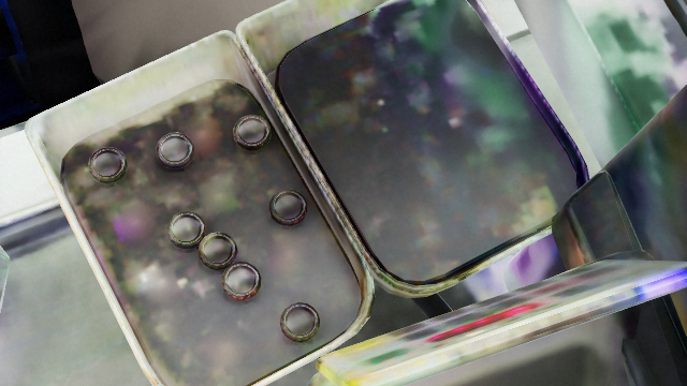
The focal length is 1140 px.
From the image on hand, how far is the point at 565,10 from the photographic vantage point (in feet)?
1.421

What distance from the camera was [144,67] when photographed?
0.417 metres

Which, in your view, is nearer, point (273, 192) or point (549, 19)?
point (273, 192)

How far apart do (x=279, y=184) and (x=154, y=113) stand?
5.5 centimetres

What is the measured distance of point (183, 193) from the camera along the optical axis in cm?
41.2

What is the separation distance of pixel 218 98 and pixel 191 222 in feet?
0.167

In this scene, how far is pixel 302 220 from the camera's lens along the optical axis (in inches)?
16.07

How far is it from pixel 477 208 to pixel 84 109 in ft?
0.481

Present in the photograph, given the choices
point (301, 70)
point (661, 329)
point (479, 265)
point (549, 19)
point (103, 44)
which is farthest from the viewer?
point (103, 44)

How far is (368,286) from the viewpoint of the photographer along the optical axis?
0.392m

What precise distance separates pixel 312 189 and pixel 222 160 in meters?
0.035

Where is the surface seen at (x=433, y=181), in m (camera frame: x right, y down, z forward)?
(0.032, -0.004, 0.409)

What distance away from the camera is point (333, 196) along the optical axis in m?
0.402

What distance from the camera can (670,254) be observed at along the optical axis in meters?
0.375

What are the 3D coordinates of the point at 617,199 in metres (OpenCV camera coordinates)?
(0.090, 0.002, 0.373)

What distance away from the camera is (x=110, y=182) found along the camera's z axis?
1.345ft

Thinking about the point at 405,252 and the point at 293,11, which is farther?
the point at 293,11
